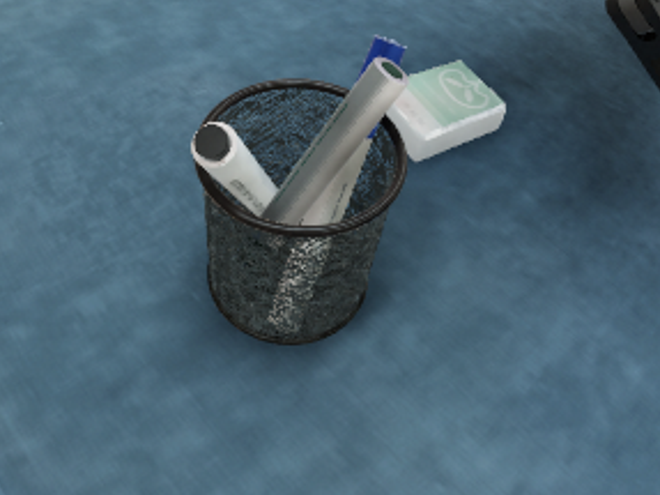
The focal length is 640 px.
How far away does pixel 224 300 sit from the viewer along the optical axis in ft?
1.011

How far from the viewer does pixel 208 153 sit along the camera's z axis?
0.207m

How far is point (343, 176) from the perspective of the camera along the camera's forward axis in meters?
0.274

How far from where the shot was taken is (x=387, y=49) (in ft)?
0.832

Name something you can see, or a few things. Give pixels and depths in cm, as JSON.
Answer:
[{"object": "black mesh pen holder", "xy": [332, 291], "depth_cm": 28.0}, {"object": "white marker", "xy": [219, 153], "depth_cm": 20.6}]

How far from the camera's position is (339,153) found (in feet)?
0.829

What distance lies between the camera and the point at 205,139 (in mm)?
207

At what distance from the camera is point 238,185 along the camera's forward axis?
9.35 inches
